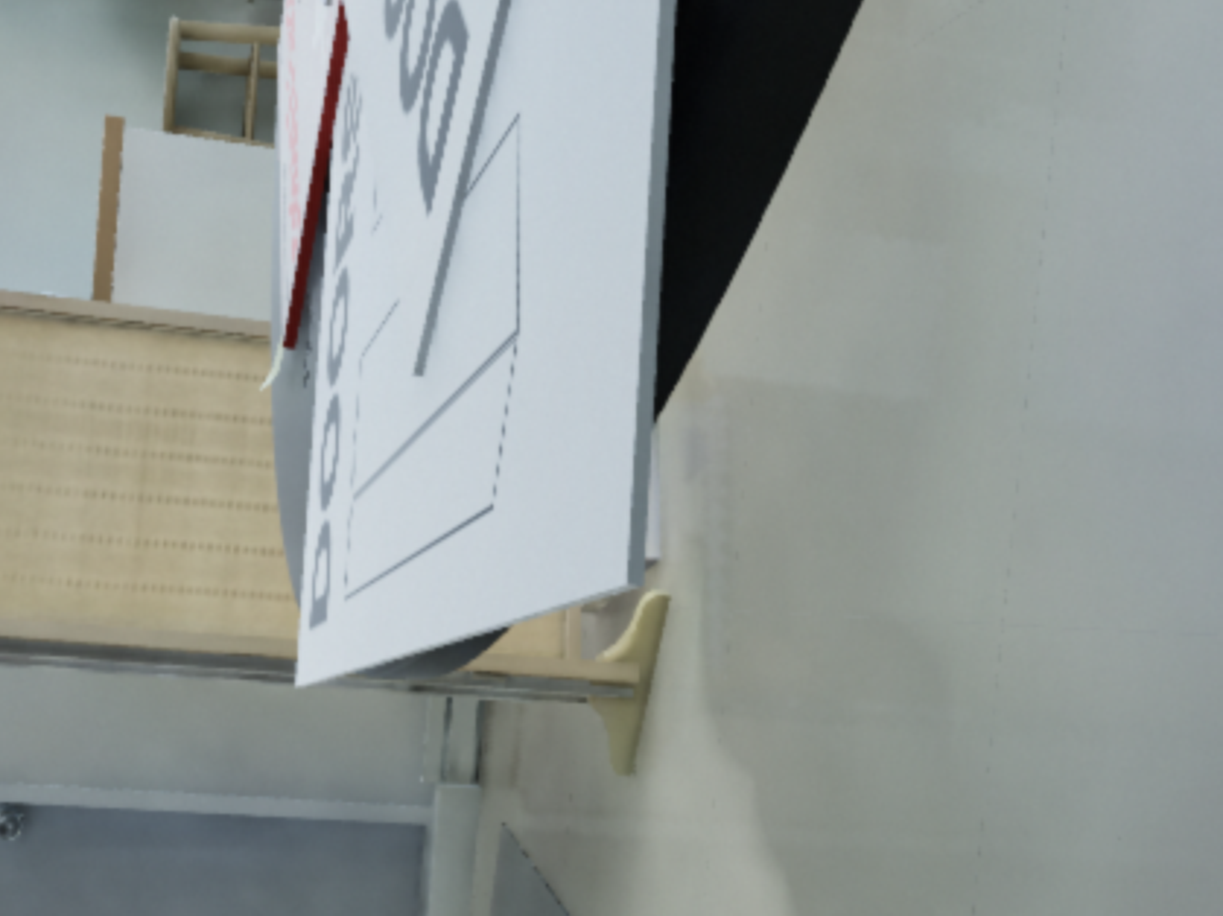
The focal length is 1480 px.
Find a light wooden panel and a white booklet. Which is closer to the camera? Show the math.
Light wooden panel: pixel (150, 514), depth ~ 205.1 cm
White booklet: pixel (485, 462), depth ~ 23.2 cm
Depths: 23.2 < 205.1
Closer: white booklet
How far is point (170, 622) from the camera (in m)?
2.029
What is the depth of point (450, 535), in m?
0.253
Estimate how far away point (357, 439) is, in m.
0.367
